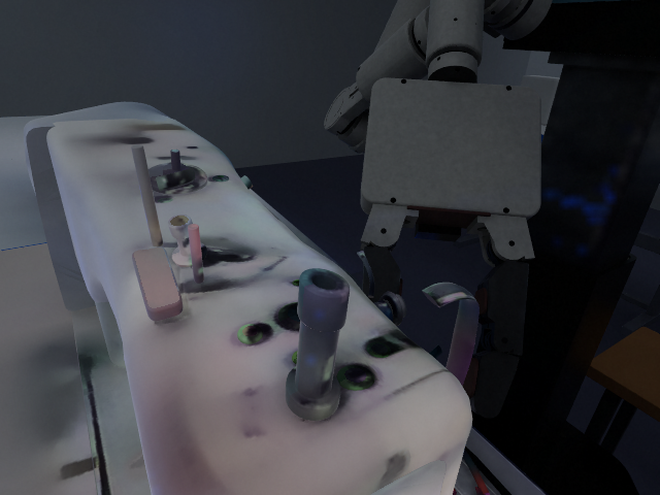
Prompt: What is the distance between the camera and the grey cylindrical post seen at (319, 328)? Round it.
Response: The camera is 10 cm from the grey cylindrical post seen at (319, 328).

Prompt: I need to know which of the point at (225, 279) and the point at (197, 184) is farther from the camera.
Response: The point at (197, 184) is the more distant one.

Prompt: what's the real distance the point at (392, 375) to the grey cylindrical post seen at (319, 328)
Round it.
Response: Best guess: 4 cm.

